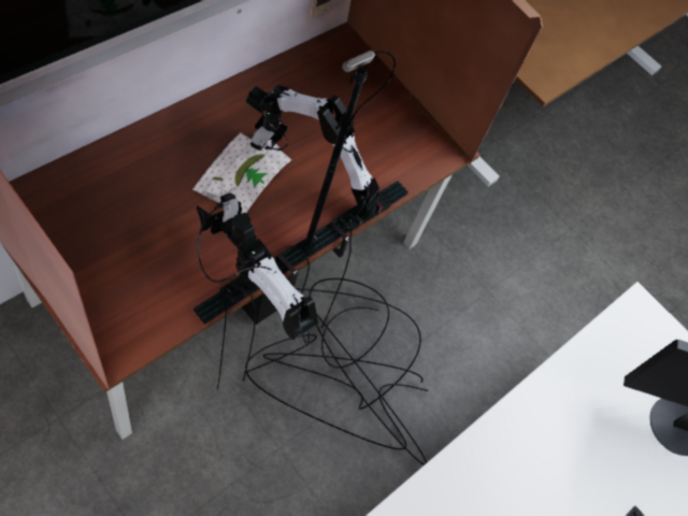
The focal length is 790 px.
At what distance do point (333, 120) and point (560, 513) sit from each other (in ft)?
4.55

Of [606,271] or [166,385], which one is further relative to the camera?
[606,271]

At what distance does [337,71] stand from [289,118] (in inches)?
12.62

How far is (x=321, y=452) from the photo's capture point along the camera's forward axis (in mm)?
3124

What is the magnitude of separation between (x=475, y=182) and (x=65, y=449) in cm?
225.1

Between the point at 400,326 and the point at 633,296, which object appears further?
the point at 400,326

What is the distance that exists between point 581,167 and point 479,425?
2090 millimetres

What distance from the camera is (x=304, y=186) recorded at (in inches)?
111.35

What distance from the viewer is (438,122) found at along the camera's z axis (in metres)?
3.08

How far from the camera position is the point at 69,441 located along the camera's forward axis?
297.0 cm

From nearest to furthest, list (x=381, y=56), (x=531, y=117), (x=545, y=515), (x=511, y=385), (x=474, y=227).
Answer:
(x=545, y=515), (x=381, y=56), (x=511, y=385), (x=474, y=227), (x=531, y=117)

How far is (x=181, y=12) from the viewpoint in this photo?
8.565 ft

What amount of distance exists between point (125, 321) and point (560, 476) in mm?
1429

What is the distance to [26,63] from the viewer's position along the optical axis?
234.5cm

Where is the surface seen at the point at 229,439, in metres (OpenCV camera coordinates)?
(-0.449, 0.711, 3.083)

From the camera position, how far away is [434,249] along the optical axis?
368.5 centimetres

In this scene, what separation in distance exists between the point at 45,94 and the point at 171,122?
52.9 cm

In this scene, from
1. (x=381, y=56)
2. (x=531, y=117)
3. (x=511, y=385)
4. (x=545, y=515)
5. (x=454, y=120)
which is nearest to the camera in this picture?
(x=545, y=515)

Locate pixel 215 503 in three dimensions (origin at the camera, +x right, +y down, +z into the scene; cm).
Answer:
(-48.4, 92.5, 295.6)

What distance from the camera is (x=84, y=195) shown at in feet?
8.70

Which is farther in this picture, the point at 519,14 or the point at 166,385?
the point at 166,385

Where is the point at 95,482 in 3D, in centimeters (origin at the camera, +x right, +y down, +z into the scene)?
(-92.5, 83.3, 291.6)

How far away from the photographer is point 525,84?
3285 millimetres
